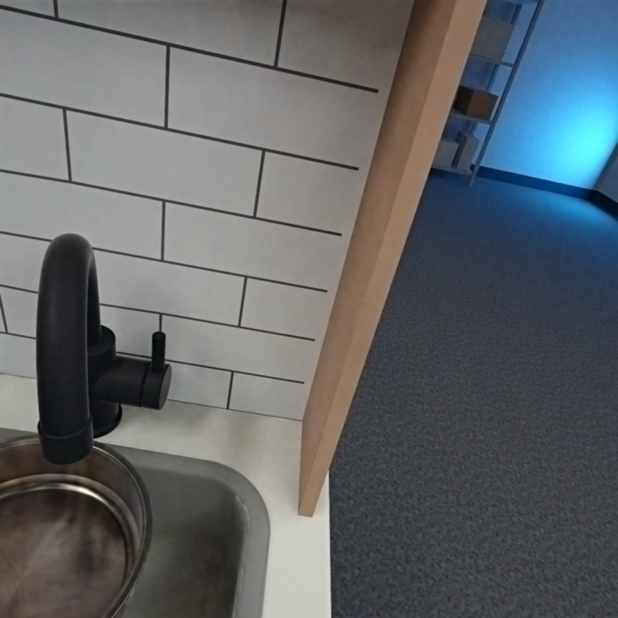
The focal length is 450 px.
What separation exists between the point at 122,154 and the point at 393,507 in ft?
3.475

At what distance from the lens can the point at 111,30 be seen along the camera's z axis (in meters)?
0.205

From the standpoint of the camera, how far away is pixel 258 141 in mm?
229

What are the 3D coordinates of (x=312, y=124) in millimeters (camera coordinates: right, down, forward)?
(2, -91, 224)

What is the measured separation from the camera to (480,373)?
1.619 meters

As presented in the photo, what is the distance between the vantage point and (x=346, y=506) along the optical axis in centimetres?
106.4

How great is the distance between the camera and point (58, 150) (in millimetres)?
234

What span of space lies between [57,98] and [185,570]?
28.4cm

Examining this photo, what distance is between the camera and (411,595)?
3.023 feet

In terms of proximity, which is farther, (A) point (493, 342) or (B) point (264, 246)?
(A) point (493, 342)

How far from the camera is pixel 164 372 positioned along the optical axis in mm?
274

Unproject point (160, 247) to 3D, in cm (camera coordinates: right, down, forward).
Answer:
(-8.5, -3.6, 26.2)

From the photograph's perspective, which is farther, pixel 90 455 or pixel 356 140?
pixel 356 140

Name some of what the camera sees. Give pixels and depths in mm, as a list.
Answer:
- tap lever (162,371): 274 mm

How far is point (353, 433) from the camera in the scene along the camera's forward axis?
1.260m

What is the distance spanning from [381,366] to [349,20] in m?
1.399

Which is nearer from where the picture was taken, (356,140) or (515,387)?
(356,140)

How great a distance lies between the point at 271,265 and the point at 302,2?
0.423 feet
